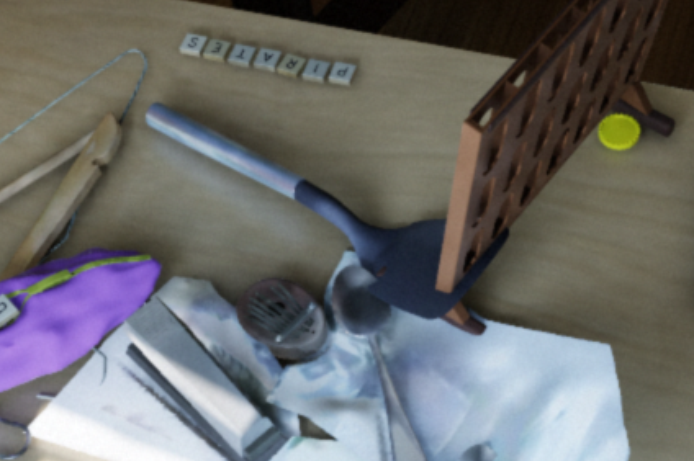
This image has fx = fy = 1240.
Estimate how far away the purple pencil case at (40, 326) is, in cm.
89.4
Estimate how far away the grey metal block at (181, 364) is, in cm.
85.3
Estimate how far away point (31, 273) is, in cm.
89.7
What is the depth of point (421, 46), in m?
1.052
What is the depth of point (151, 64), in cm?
105.8
